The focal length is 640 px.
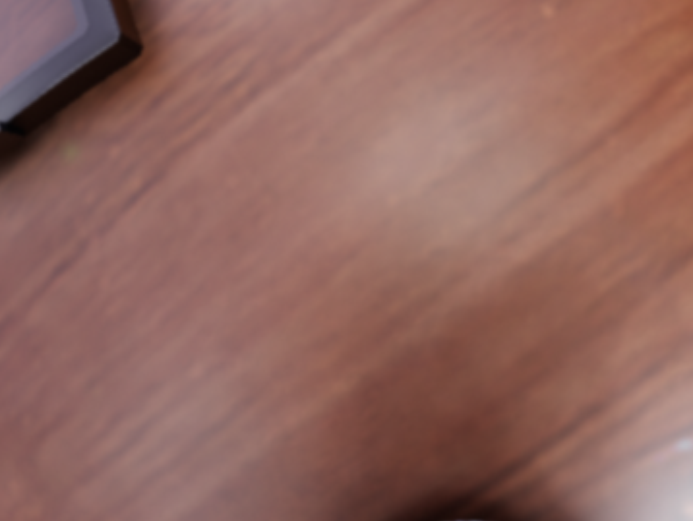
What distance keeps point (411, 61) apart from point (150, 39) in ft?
0.156

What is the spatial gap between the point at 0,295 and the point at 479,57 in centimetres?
9.8

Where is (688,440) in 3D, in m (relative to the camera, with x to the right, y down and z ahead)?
(0.054, 0.029, 0.089)

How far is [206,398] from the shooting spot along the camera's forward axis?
105 millimetres

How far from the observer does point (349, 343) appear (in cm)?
10.0

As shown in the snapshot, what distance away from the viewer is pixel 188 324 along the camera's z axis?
0.105m

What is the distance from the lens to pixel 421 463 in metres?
0.097

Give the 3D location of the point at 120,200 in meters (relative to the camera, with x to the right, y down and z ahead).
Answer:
(-0.040, -0.011, 0.108)

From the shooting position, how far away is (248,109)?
0.340 ft

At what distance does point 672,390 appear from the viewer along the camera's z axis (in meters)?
0.089

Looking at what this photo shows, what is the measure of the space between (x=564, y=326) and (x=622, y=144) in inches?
1.19

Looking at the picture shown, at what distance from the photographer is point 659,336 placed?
0.090 meters

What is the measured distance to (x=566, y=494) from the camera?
0.093 meters

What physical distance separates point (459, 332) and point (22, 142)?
0.294 ft

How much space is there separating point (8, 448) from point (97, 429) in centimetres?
2.4

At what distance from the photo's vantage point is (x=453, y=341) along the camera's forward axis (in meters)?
0.097

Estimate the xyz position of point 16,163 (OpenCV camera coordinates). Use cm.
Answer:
(-6.5, -1.9, 11.3)
